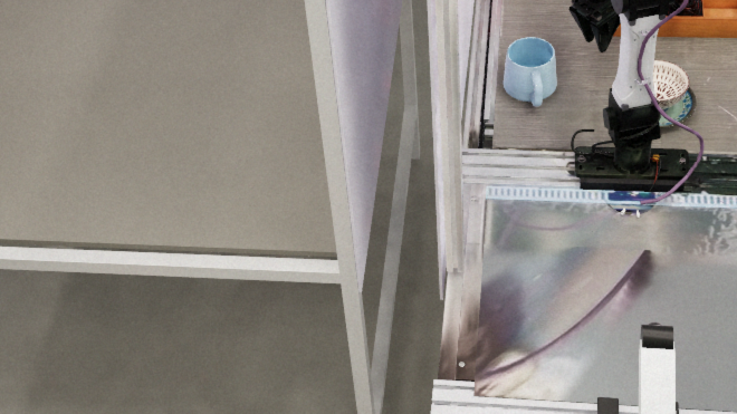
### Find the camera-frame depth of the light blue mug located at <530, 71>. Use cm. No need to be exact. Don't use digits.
two hundred fifty-two centimetres

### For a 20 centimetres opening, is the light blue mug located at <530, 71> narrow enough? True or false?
true

